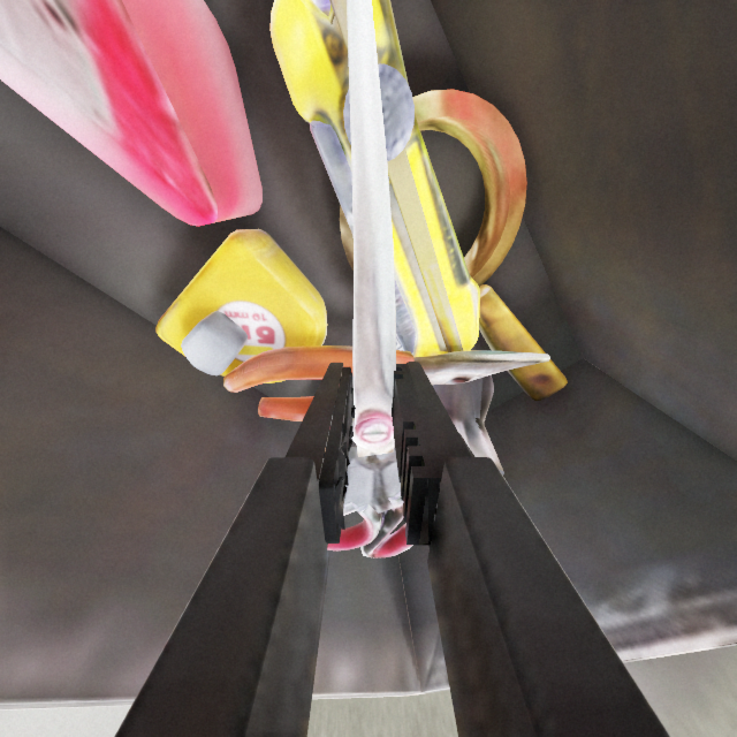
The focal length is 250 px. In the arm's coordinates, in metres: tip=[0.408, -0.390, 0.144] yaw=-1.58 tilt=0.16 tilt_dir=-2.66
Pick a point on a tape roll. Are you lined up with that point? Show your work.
Tape roll: at (502, 160)
Where the gripper would land: (359, 285)
Offset right in the picture ≈ 0.058 m
Offset up in the picture ≈ 0.056 m
Picture right, in the arm's axes = (cos(yaw), sin(yaw)) = (cos(-1.58), sin(-1.58)) = (-0.009, -1.000)
Picture up, in the arm's axes = (-sin(yaw), cos(yaw)) = (1.000, -0.009)
Move = offset right · picture right + offset up · picture up = 0.058 · (-0.009, -1.000) + 0.056 · (1.000, -0.009) = (0.055, -0.059) m
New position = tip + move = (0.408, -0.390) + (0.055, -0.059) = (0.463, -0.449) m
Length of the move = √(0.055² + (-0.059)²) = 0.081 m
Lined up (within 0.02 m)? 0.081 ≥ 0.02, so no
